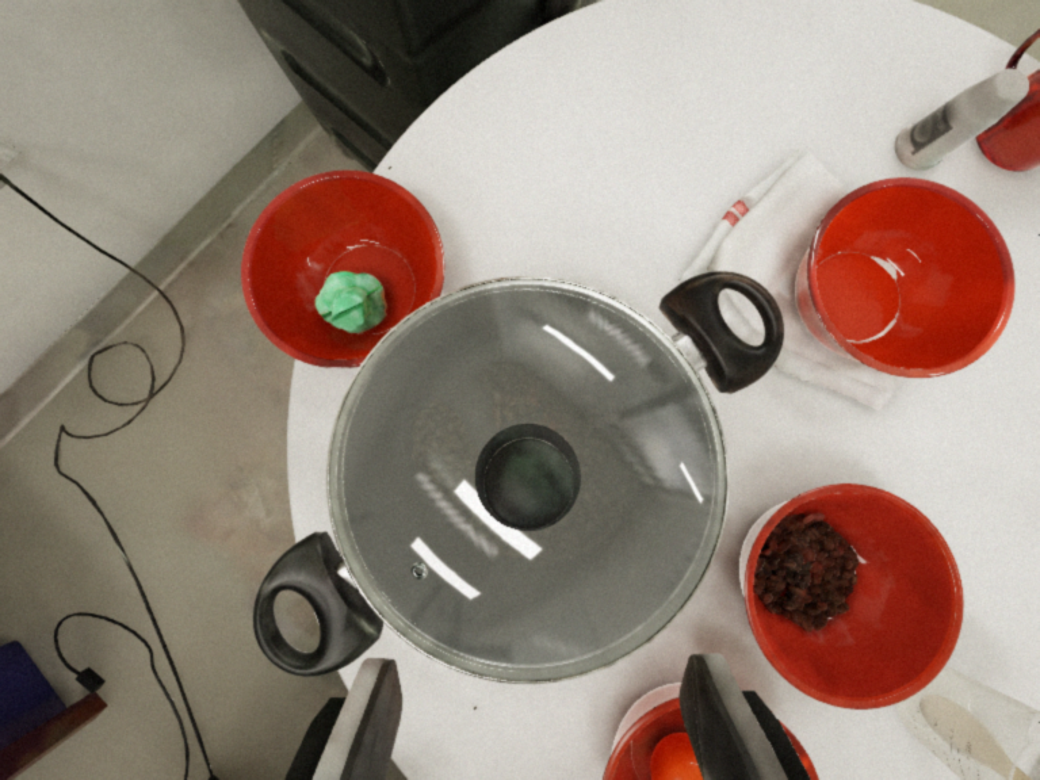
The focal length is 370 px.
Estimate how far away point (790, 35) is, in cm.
37.5
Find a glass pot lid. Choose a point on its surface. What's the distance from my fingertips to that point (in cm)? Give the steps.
Where the fingertips would meet: pixel (540, 641), depth ~ 9.7 cm
Glass pot lid: pixel (459, 439), depth ~ 21.4 cm
Ahead = object depth - fingertip depth = 21.4 - 9.7 = 11.7 cm
Right of the fingertips ~ -4.0 cm
Down from the fingertips ~ -3.7 cm
Distance = sqrt(ahead**2 + right**2 + down**2) = sqrt(11.7**2 + (-4.0)**2 + (-3.7)**2) = 12.9 cm
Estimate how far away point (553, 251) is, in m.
0.36
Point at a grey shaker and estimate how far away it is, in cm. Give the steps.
Location: (981, 98)
Edges: (950, 99), (974, 137)
Size in pixels = sqrt((974 - 950)**2 + (137 - 99)**2) = 45 px
Actual size ~ 3.9 cm
Depth = focal length * actual size / size in pixels = 370 * 3.9 / 45 = 32.1 cm
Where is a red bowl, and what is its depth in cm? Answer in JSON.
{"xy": [921, 241], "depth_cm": 33.2}
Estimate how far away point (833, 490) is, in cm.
28.6
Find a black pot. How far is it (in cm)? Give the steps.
Location: (336, 600)
Edges: (276, 561), (341, 668)
Size in pixels = sqrt((341 - 276)**2 + (668 - 561)**2) = 125 px
Actual size ~ 7.6 cm
Depth = focal length * actual size / size in pixels = 370 * 7.6 / 125 = 22.5 cm
